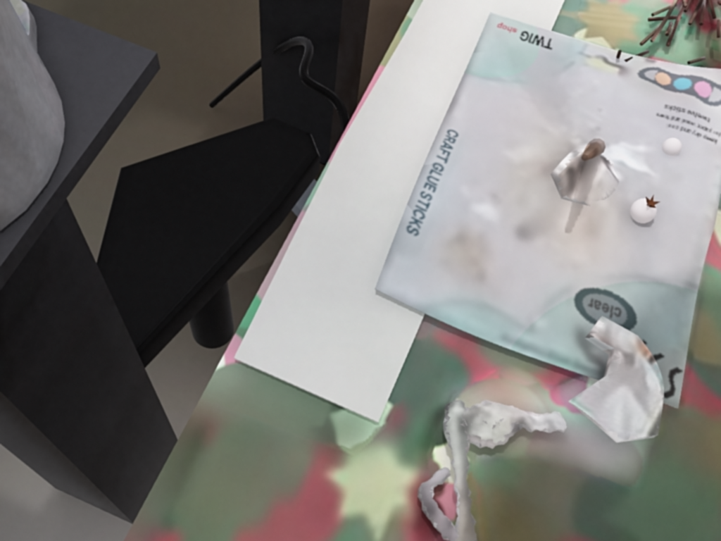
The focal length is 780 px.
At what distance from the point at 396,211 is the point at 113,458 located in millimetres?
533

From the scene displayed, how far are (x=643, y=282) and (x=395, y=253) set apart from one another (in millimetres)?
122

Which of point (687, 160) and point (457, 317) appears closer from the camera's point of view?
point (457, 317)

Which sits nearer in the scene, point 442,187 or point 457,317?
point 457,317

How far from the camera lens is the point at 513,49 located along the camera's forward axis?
1.465 ft

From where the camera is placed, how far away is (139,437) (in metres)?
0.854

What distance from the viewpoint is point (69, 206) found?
510 mm

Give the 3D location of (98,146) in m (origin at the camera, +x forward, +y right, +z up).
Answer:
(0.388, -0.129, 0.061)

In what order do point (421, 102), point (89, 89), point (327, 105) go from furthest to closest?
1. point (327, 105)
2. point (421, 102)
3. point (89, 89)

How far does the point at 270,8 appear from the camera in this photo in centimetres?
101.2

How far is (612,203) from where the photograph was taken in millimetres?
400

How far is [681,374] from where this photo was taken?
1.182ft

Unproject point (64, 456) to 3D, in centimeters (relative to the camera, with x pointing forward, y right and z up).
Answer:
(67.8, -25.6, -16.1)

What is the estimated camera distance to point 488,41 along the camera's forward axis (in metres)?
0.448

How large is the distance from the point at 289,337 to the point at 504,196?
5.23 inches

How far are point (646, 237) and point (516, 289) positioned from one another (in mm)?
75

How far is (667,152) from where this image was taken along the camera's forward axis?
1.366ft
